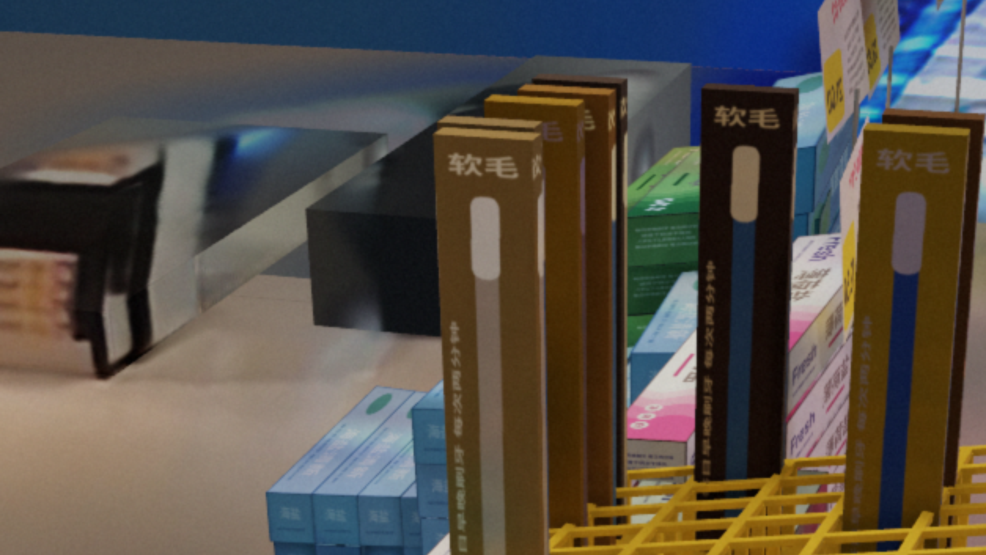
<question>What width must the gripper clear to close on the toothbrush pack at <732, 118> in cm?</question>
<answer>4.3</answer>
<question>What length does the toothbrush pack at <732, 118> have in cm?</question>
<answer>19.0</answer>
<question>Give me the range from the camera to the toothbrush pack at <732, 118>. Answer in cm.</question>
<answer>81.0</answer>
